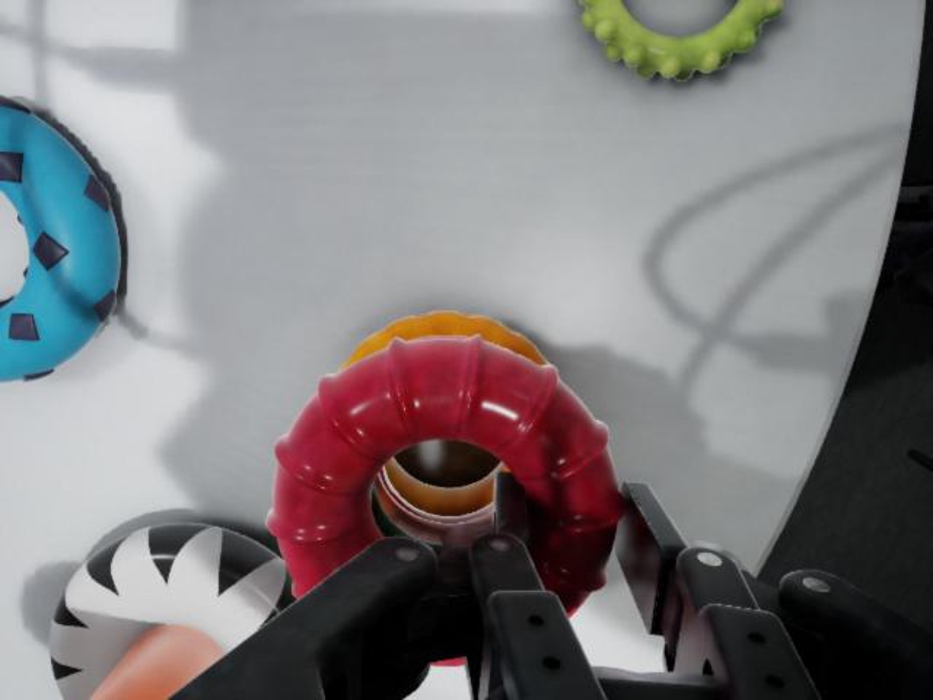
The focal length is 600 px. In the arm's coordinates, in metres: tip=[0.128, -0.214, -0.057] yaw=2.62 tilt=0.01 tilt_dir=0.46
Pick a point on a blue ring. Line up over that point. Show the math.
Blue ring: pixel (89, 280)
Going straight down, the gripper lands at: (561, 493)
Offset right in the picture ≈ -0.156 m
Offset up in the picture ≈ 0.048 m
Picture right, in the arm's axes = (cos(yaw), sin(yaw)) = (cos(2.62), sin(2.62)) = (-0.867, 0.498)
Picture up, in the arm's axes = (-sin(yaw), cos(yaw)) = (-0.498, -0.867)
Move = offset right × picture right + offset up × picture up = -0.156 × (-0.867, 0.498) + 0.048 × (-0.498, -0.867) = (0.111, -0.119) m
Target = tip + move = (0.128, -0.214) + (0.111, -0.119) = (0.239, -0.333) m
Length of the move = √(0.111² + (-0.119)²) = 0.163 m
Lined up already (within 0.02 m)? 0.163 ≥ 0.02, so no
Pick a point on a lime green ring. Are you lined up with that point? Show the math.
Lime green ring: pixel (621, 45)
Going straight down, the gripper lands at: (561, 493)
Offset right in the picture ≈ 0.009 m
Offset up in the picture ≈ 0.132 m
Picture right, in the arm's axes = (cos(yaw), sin(yaw)) = (cos(2.62), sin(2.62)) = (-0.867, 0.498)
Picture up, in the arm's axes = (-sin(yaw), cos(yaw)) = (-0.498, -0.867)
Move = offset right × picture right + offset up × picture up = 0.009 × (-0.867, 0.498) + 0.132 × (-0.498, -0.867) = (-0.074, -0.110) m
Target = tip + move = (0.128, -0.214) + (-0.074, -0.110) = (0.054, -0.324) m
Length of the move = √((-0.074)² + (-0.110)²) = 0.133 m
Lined up (within 0.02 m)? 0.133 ≥ 0.02, so no
